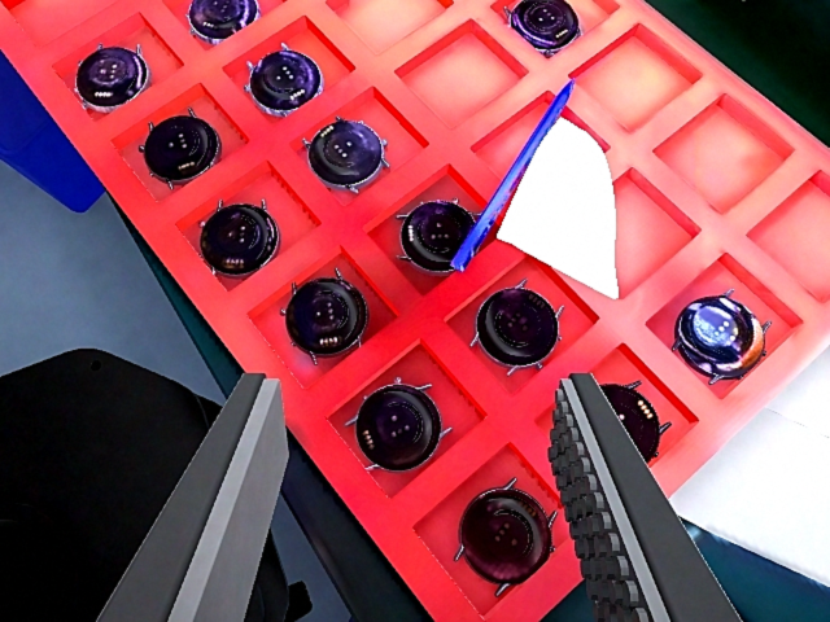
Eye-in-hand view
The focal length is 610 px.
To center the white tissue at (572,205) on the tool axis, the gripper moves 3.3 in right and 0.8 in down.
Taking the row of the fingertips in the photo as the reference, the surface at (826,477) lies below it.
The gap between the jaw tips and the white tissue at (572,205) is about 9.0 in.
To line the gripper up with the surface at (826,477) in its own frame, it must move 5.6 in down.
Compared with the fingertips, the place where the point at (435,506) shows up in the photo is lower.
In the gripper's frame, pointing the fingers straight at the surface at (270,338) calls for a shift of 3.1 in left and 3.3 in down.
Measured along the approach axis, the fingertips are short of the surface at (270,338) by 6.9 in.
